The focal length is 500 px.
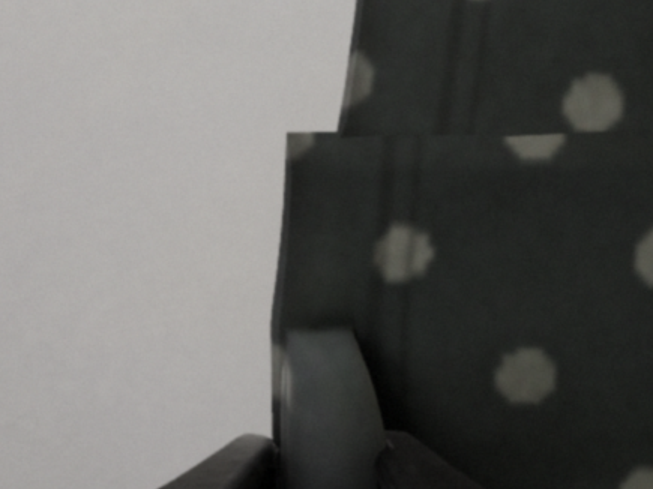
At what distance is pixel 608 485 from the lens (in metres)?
0.073

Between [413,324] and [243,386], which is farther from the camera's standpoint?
[243,386]

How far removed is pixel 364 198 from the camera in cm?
7.3

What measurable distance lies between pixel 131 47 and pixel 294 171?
275mm

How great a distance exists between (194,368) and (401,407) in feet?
0.846

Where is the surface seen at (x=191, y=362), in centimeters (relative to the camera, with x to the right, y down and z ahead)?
(-8.3, 7.3, 31.0)

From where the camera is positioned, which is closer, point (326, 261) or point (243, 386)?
point (326, 261)

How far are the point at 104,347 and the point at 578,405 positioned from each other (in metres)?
0.292

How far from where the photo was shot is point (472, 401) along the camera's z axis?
0.074 m

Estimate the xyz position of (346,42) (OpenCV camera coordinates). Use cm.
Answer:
(1.2, -12.3, 31.1)

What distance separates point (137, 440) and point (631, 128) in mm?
318

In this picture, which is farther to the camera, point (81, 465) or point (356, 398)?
point (81, 465)

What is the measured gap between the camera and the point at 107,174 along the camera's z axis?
0.304 metres

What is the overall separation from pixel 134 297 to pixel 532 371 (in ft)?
0.906

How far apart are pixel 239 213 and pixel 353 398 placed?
0.256m

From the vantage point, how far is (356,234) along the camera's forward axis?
0.241ft

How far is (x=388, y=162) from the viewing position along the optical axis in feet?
0.239

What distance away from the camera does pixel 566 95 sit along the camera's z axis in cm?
7.2

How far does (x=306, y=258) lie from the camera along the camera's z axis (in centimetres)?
7.3

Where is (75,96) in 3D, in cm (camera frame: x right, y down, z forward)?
(-14.6, -8.6, 30.1)

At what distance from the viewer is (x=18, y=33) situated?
299mm
